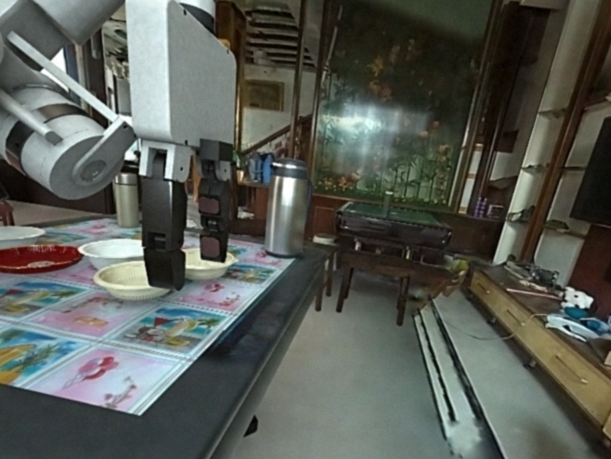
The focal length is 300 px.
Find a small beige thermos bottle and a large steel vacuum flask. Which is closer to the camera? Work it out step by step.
Small beige thermos bottle: at (131, 218), depth ~ 105.1 cm
Large steel vacuum flask: at (288, 223), depth ~ 92.1 cm
Comparison: 92.1 < 105.1
Closer: large steel vacuum flask
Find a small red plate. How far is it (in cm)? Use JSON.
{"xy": [23, 264], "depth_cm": 65.8}
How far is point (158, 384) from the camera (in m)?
0.384
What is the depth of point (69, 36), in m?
0.322
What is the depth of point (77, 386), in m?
0.364
